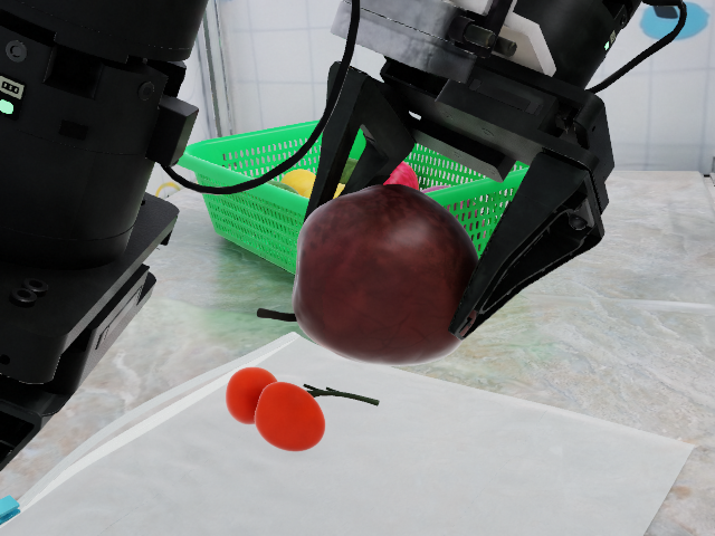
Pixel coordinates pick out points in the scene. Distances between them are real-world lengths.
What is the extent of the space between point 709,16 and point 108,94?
1048 millimetres

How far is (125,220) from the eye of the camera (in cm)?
20.8

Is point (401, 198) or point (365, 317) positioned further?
point (401, 198)

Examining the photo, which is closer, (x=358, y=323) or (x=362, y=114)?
(x=358, y=323)

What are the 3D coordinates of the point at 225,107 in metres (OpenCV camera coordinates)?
(-0.207, -0.251, 1.249)

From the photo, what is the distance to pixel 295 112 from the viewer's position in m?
1.253

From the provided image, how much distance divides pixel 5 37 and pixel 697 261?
691 mm

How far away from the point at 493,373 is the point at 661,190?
1.679 ft

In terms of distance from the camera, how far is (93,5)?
16.9 cm

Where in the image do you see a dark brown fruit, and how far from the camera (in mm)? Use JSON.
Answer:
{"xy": [402, 268], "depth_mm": 302}

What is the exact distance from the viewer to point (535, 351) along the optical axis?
593 millimetres

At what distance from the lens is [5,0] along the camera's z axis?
168mm

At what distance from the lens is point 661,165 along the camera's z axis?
1128mm

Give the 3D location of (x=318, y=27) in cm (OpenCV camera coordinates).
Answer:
(-5.8, -36.0, 119.5)

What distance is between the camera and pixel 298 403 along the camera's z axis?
0.470 metres

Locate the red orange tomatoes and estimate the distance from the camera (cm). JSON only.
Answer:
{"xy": [284, 408], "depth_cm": 46.7}

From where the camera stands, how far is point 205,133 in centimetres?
126.1

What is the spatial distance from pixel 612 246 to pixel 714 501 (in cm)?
40.5

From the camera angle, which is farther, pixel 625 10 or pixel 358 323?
pixel 625 10
